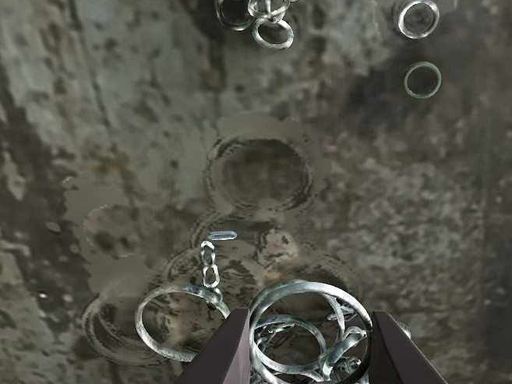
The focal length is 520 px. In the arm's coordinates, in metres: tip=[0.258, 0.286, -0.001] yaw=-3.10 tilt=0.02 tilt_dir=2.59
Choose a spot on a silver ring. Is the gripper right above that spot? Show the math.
Silver ring: pixel (138, 320)
Going straight down, the gripper lands at: (307, 242)
Offset right in the image ≈ -0.046 m
Offset up in the image ≈ -0.023 m
Image right, in the arm's axes = (cos(yaw), sin(yaw)) = (cos(-3.10), sin(-3.10)) = (-0.999, -0.042)
Image up, in the arm's axes = (-sin(yaw), cos(yaw)) = (0.042, -0.999)
Move = offset right × image right + offset up × image up = -0.046 × (-0.999, -0.042) + (-0.023) × (0.042, -0.999) = (0.045, 0.025) m
New position = tip + move = (0.258, 0.286) + (0.045, 0.025) = (0.303, 0.311) m
Length of the move = √(0.045² + 0.025²) = 0.051 m
Lined up (within 0.02 m)? 0.051 ≥ 0.02, so no
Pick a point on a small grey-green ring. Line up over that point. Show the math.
Small grey-green ring: pixel (407, 73)
Going straight down, the gripper lands at: (307, 242)
Offset right in the image ≈ 0.020 m
Offset up in the image ≈ 0.046 m
Image right, in the arm's axes = (cos(yaw), sin(yaw)) = (cos(-3.10), sin(-3.10)) = (-0.999, -0.042)
Image up, in the arm's axes = (-sin(yaw), cos(yaw)) = (0.042, -0.999)
Move = offset right × image right + offset up × image up = 0.020 × (-0.999, -0.042) + 0.046 × (0.042, -0.999) = (-0.018, -0.047) m
New position = tip + move = (0.258, 0.286) + (-0.018, -0.047) = (0.240, 0.239) m
Length of the move = √((-0.018)² + (-0.047)²) = 0.050 m
Already lined up (within 0.02 m)? 0.050 ≥ 0.02, so no
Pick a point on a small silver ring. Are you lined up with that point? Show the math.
Small silver ring: pixel (432, 25)
Going straight down, the gripper lands at: (307, 242)
Offset right in the image ≈ 0.024 m
Offset up in the image ≈ 0.057 m
Image right, in the arm's axes = (cos(yaw), sin(yaw)) = (cos(-3.10), sin(-3.10)) = (-0.999, -0.042)
Image up, in the arm's axes = (-sin(yaw), cos(yaw)) = (0.042, -0.999)
Move = offset right × image right + offset up × image up = 0.024 × (-0.999, -0.042) + 0.057 × (0.042, -0.999) = (-0.022, -0.058) m
New position = tip + move = (0.258, 0.286) + (-0.022, -0.058) = (0.236, 0.228) m
Length of the move = √((-0.022)² + (-0.058)²) = 0.062 m
Lined up (within 0.02 m)? 0.062 ≥ 0.02, so no
